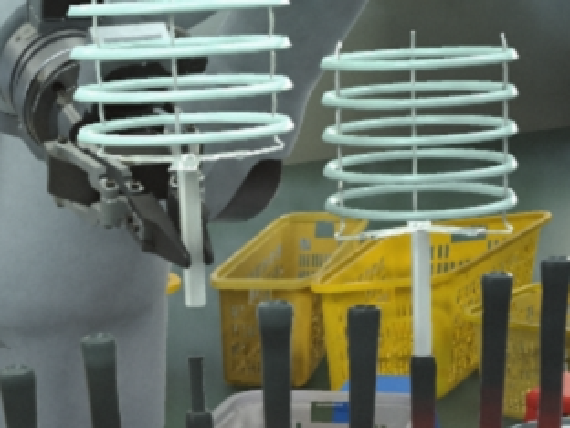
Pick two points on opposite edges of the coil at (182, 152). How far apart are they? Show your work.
Physical span: about 9.8 cm
Edges: (96, 155), (283, 149)
Span in pixels = sqrt((283 - 96)^2 + (155 - 149)^2) = 187 px
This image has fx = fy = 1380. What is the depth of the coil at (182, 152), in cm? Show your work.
Distance = focal length * physical span / span in pixels = 1380 * 9.8 / 187 = 72.3 cm
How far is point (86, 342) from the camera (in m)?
0.69
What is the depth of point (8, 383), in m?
0.66
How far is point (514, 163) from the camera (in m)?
0.77
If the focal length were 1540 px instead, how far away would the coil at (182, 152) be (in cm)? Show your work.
Distance = focal length * physical span / span in pixels = 1540 * 9.8 / 187 = 80.7 cm
